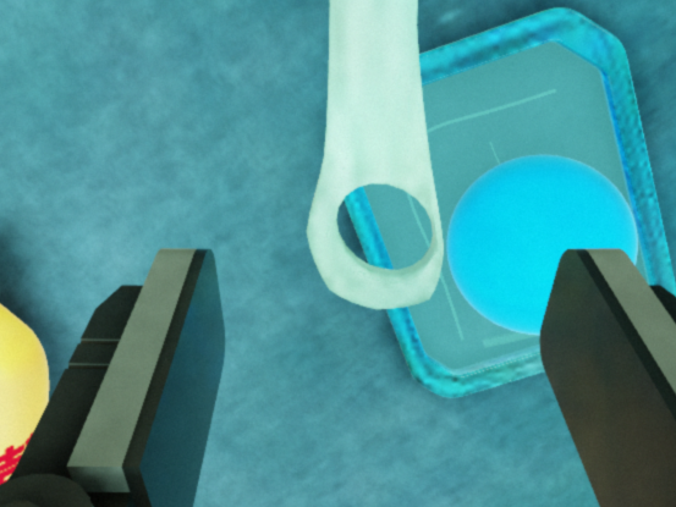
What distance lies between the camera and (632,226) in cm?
19.0

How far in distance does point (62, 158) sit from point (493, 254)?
16.7cm

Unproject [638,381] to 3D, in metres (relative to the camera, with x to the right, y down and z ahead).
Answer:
(0.033, 0.014, 0.066)

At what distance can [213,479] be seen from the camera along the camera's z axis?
0.921ft

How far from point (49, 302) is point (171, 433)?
0.214 m

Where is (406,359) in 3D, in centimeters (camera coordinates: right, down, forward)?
(2.9, 4.5, 25.6)

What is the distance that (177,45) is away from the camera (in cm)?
22.3

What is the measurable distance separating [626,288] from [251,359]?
8.09 inches

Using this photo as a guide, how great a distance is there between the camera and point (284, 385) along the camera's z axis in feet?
0.875

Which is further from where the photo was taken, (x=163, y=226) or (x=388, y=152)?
(x=163, y=226)

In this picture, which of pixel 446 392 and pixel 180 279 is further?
pixel 446 392

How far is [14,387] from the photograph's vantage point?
216 mm

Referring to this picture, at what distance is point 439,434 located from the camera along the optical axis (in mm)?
276

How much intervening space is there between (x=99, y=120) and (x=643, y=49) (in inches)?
8.17

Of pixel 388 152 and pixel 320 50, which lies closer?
pixel 388 152

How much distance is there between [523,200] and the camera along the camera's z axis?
0.185 m

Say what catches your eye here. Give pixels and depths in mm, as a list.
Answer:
- mint green brush [358, 144]: 109 mm

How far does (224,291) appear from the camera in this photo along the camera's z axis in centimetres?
25.3
